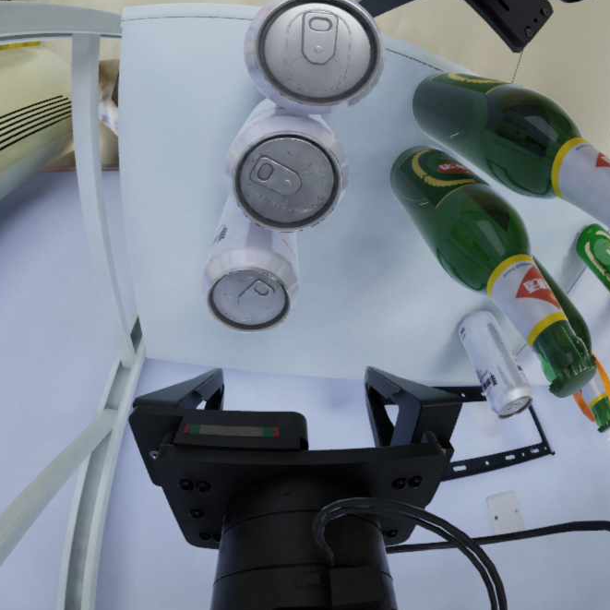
How far to the side of the end effector does the green beer bottle at pixel (465, 219) lie?
right by 0.110 m
how far the surface at (486, 87) from gripper fingers
0.236 m
In the wrist camera image, does the gripper need to move up or down to point straight at the green beer bottle at pixel (465, 219)?
up
if the hand moves 0.099 m straight ahead, does it still fall short of the surface at (86, 436)
no
How far must I push the gripper forward so the fingertips line up with the green beer bottle at pixel (465, 219)?
0.020 m
quick check: the surface at (587, 394) left or right of the tool tip
right
How far ahead of the fingertips, along the gripper's axis, is the surface at (587, 394)?
0.013 m
